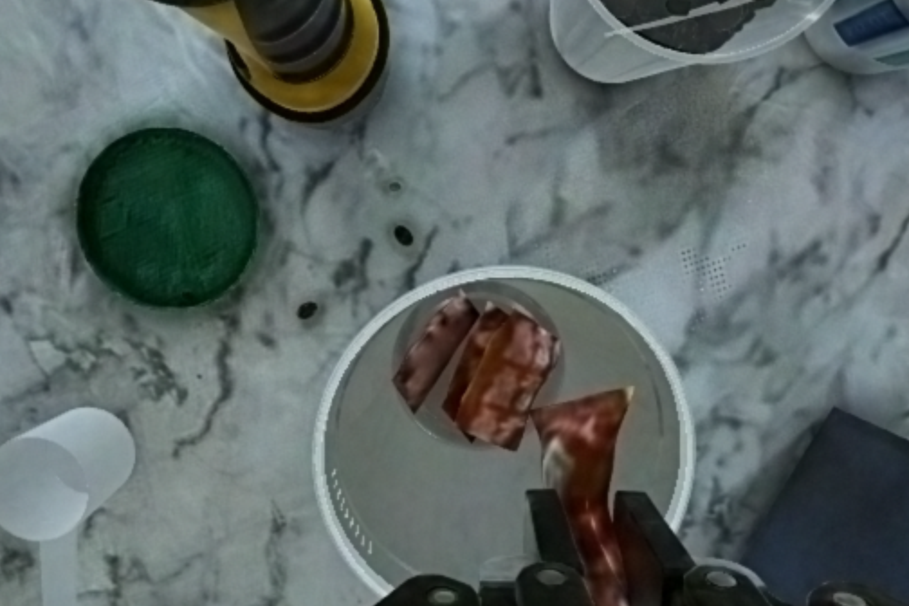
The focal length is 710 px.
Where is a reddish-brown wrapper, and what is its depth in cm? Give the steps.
Pixel: (509, 367)
Opposite edges: (482, 439), (536, 323)
Apparent size = sqrt((536 - 482)**2 + (439 - 323)**2) = 128 px
Physical size ~ 6.1 cm
Distance = focal length * physical size / apparent size = 710 * 6.1 / 128 = 33.8 cm
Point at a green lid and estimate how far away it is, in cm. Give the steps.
Pixel: (199, 231)
Opposite edges: (75, 219), (262, 219)
Apparent size = 262 - 75 = 187 px
Physical size ~ 8.9 cm
Distance = focal length * physical size / apparent size = 710 * 8.9 / 187 = 33.8 cm
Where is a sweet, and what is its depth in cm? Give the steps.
Pixel: (451, 332)
Opposite edges: (402, 396), (467, 296)
Apparent size = sqrt((467 - 402)**2 + (396 - 296)**2) = 119 px
Physical size ~ 5.6 cm
Distance = focal length * physical size / apparent size = 710 * 5.6 / 119 = 33.4 cm
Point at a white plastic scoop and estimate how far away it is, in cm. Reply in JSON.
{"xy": [80, 460], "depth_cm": 30.1}
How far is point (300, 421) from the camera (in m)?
0.350
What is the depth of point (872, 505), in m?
0.293
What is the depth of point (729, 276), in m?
0.344
